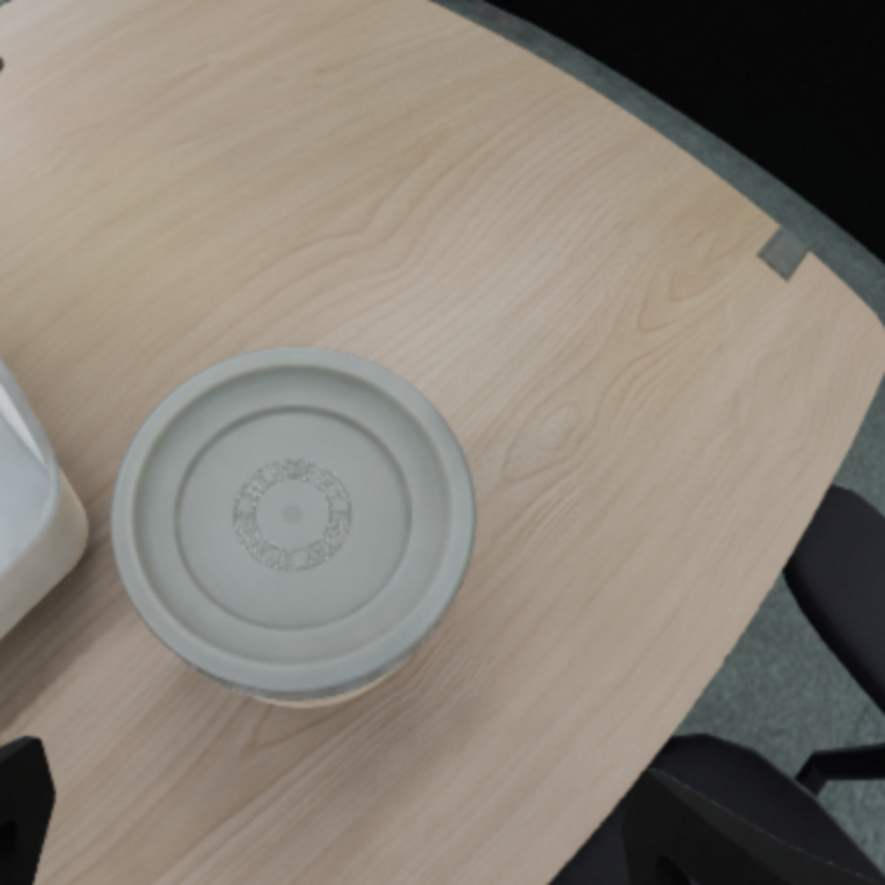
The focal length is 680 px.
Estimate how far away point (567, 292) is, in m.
0.272
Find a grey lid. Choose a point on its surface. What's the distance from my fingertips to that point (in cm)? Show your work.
Where the fingertips would meet: at (338, 798), depth ≈ 10.3 cm
Grey lid: at (329, 553), depth ≈ 14.7 cm
Forward = object depth − fingertip depth = 14.7 − 10.3 = 4.4 cm
Right of the fingertips ≈ -0.3 cm
Down from the fingertips ≈ -3.7 cm
Straight-line distance = √(forward² + right² + down²) = √(4.4² + (-0.3)² + (-3.7)²) = 5.8 cm
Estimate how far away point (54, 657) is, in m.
0.211
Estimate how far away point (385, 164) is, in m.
0.294
